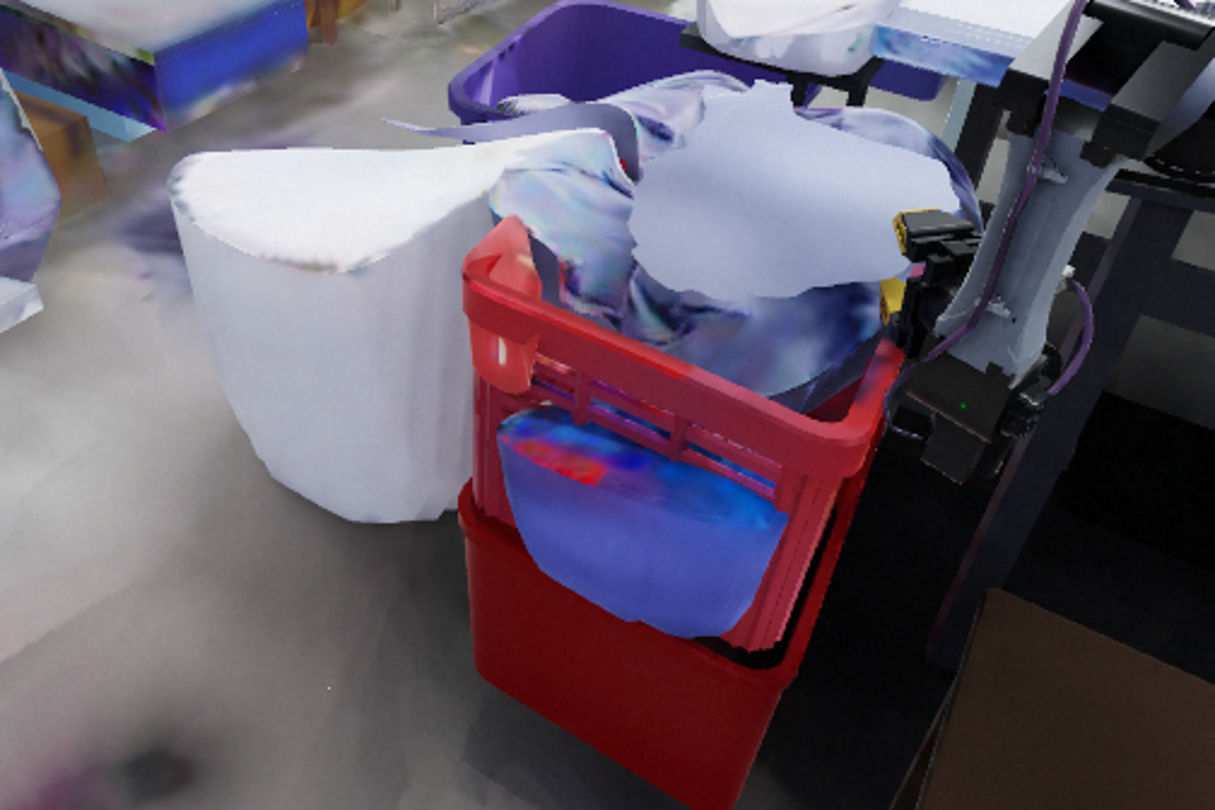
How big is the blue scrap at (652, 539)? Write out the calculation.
Actual size ≈ 25.4 cm
Opposite edges: (504, 475), (759, 585)
Size in pixels = √((759 - 504)² + (585 - 475)²) = 278 px
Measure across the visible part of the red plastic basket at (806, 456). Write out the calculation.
Actual size ≈ 35.5 cm
Opposite edges: (472, 360), (835, 501)
Size in pixels = √((835 - 472)² + (501 - 360)²) = 389 px
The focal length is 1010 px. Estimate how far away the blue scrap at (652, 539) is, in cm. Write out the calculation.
Distance from the camera = focal length · actual size / size in pixels = 1010 · 25.4 / 278 = 92.3 cm
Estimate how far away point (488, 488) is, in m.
1.08
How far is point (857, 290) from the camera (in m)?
1.06
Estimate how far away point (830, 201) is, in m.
1.01
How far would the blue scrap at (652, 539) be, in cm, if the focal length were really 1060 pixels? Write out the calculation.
Distance from the camera = focal length · actual size / size in pixels = 1060 · 25.4 / 278 = 96.8 cm
